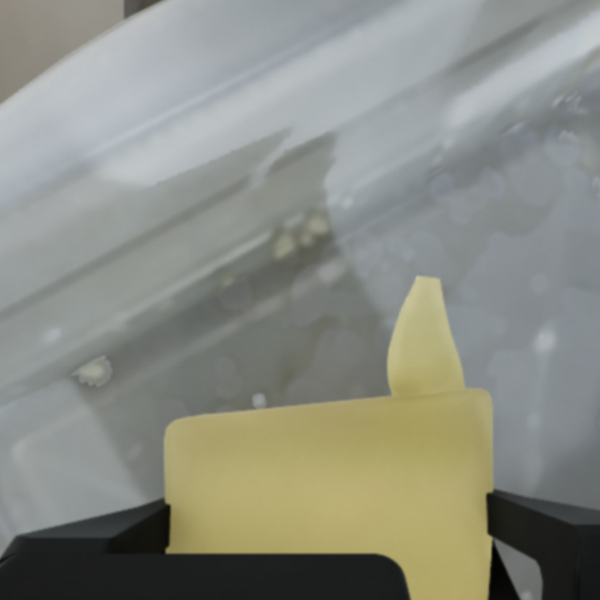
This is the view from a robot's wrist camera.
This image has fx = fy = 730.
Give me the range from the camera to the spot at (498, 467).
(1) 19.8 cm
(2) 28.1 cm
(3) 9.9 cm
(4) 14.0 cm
(2) 28.1 cm
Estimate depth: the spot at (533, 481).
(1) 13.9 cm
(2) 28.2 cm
(2) 28.2 cm
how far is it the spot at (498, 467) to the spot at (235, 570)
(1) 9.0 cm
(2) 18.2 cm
(2) 18.2 cm
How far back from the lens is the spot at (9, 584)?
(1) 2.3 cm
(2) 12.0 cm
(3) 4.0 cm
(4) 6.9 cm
(2) 12.0 cm
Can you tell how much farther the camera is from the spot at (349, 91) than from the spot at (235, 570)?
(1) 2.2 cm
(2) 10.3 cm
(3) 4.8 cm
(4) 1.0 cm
(3) 4.8 cm
